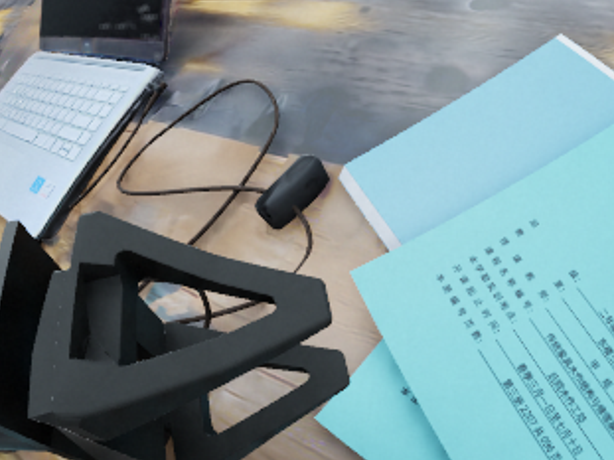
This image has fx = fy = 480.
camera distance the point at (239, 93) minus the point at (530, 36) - 8.5 centimeters
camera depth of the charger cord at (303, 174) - 33.0 centimeters
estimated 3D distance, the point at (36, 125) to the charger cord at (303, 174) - 37.0 centimeters
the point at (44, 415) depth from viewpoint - 10.6 centimeters
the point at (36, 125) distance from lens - 49.9 centimeters
